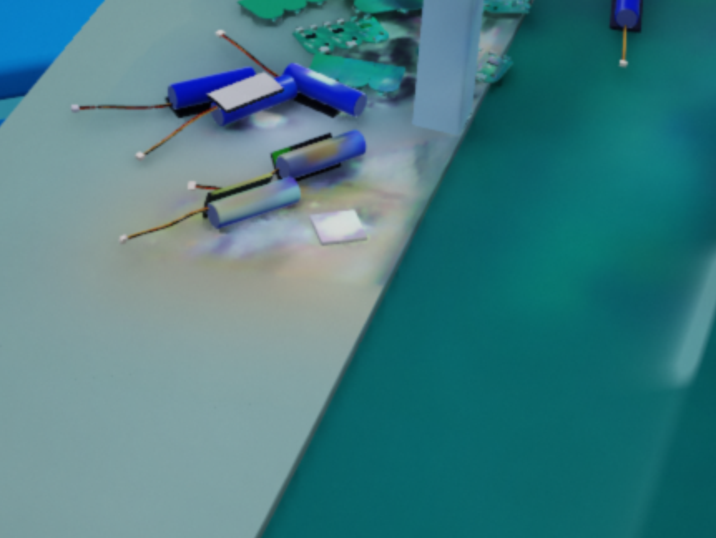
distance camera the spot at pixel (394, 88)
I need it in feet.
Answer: About 5.7 ft.
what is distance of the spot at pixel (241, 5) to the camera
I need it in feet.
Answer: About 6.0 ft.
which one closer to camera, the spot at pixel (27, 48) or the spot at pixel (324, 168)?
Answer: The spot at pixel (324, 168).
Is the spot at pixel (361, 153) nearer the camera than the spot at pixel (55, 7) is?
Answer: Yes.
